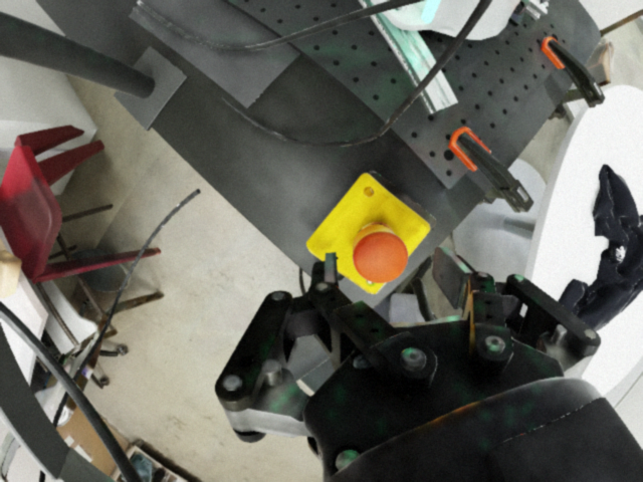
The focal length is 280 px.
Can you tell how far pixel <157, 341> is from the camera, in m? Tell me briefly.
Answer:
In this image, the depth of pixel <157, 341> is roughly 1.258m.
Checking: how far is the emergency stop button located at <378, 258> from my camera right now, in m? Answer in a sentence.
Answer:
The emergency stop button located at <378, 258> appears at a camera distance of 0.178m.
Is pixel <187, 411> located more distant from the camera compared to pixel <253, 274>? Write 1 for yes and 0 for no.
Answer:
1
